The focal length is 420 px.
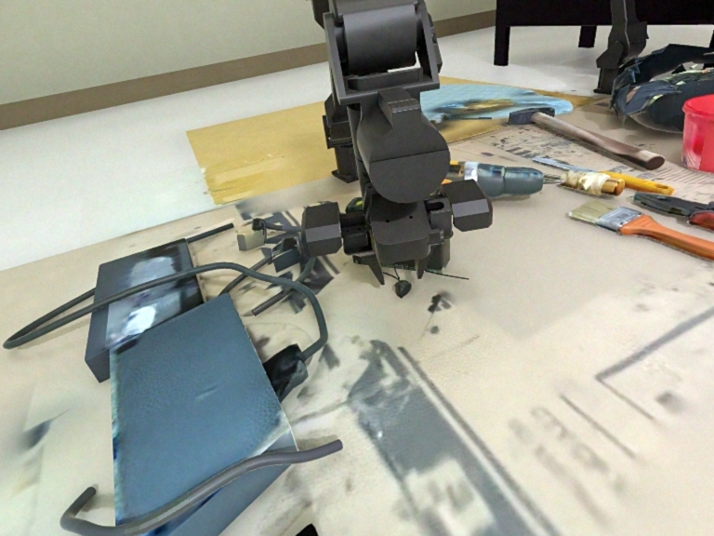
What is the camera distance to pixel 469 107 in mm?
1135

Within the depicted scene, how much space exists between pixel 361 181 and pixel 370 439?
0.736 feet

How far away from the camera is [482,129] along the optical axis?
986 millimetres

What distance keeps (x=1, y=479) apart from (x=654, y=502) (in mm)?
491

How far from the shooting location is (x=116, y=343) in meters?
0.425

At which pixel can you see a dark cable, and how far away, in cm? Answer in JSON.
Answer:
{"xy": [323, 332], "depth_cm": 43.2}

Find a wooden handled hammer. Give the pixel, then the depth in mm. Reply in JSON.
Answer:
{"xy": [651, 158], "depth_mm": 662}

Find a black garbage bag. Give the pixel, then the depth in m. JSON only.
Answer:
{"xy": [654, 111], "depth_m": 0.773}

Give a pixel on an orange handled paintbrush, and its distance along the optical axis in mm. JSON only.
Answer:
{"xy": [619, 217], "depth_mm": 541}

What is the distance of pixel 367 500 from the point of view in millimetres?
293

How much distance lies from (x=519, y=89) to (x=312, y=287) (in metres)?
1.044

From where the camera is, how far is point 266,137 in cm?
119.5

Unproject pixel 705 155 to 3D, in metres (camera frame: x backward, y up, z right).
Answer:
(-0.632, 0.169, 0.525)

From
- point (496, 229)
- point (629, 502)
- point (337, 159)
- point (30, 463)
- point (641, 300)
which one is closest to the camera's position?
point (629, 502)

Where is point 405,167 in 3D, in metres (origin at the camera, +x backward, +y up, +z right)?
(-0.287, 0.068, 0.033)

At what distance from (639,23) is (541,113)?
14.53 inches

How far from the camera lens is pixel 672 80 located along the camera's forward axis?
83.9 centimetres

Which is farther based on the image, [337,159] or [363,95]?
[337,159]

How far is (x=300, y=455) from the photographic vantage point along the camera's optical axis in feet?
0.964

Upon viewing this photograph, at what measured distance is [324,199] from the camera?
2.475 feet

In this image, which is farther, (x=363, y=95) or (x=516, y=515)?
(x=363, y=95)

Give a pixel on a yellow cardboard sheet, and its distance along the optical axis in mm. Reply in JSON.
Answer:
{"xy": [259, 163], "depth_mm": 994}
